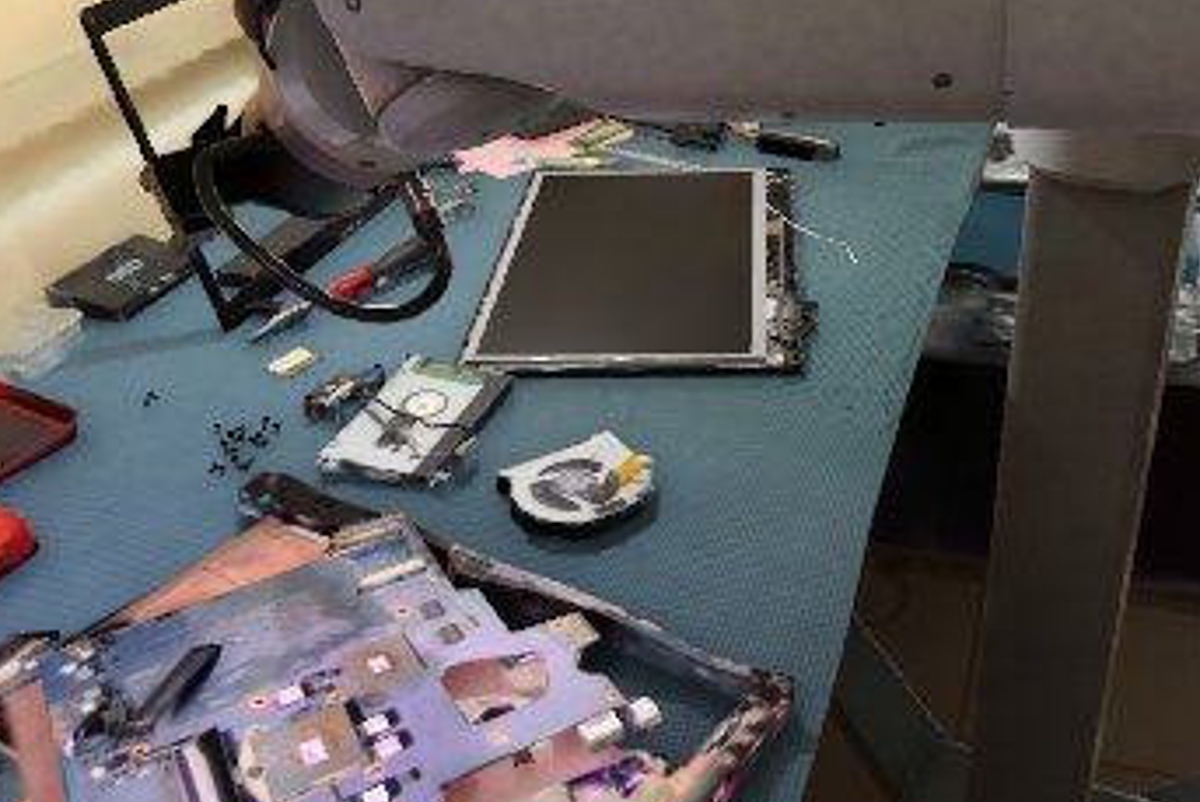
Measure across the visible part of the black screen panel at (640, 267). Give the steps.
True size ≈ 19.3 cm
Endpoints: (496, 270), (766, 265)
Size in the image = √((766 − 496)² + (270 − 265)²) = 270 px
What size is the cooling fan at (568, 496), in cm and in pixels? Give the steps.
True size ≈ 8.3 cm
Endpoints: (511, 518), (653, 464)
Size in the image = √((653 − 511)² + (518 − 464)²) = 152 px
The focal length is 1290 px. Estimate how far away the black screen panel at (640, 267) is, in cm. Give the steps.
Depth = focal length × true size ÷ size in the image = 1290 × 19.3 ÷ 270 = 92.2 cm
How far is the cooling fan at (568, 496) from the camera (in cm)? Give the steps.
Depth = focal length × true size ÷ size in the image = 1290 × 8.3 ÷ 152 = 70.4 cm
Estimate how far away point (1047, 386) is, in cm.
89.3
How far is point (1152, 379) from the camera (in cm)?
86.3
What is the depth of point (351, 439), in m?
0.74
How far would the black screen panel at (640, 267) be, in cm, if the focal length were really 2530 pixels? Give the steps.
Depth = focal length × true size ÷ size in the image = 2530 × 19.3 ÷ 270 = 180.8 cm
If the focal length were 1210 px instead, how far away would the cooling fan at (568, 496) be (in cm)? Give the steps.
Depth = focal length × true size ÷ size in the image = 1210 × 8.3 ÷ 152 = 66.1 cm
